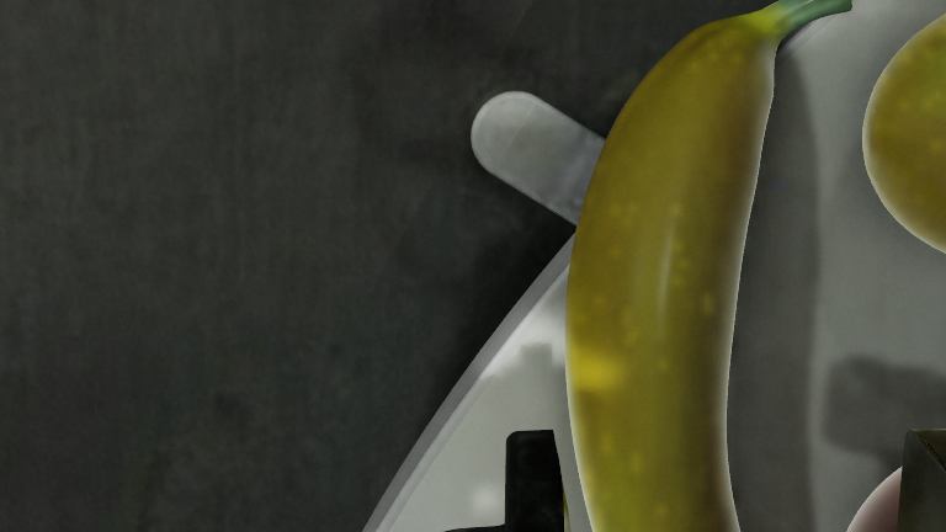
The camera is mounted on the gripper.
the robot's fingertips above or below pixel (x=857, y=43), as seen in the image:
below
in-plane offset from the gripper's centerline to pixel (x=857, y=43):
right 0.044 m, then up 0.061 m
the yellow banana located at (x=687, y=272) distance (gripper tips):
0.051 m
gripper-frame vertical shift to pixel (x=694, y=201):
up 0.033 m
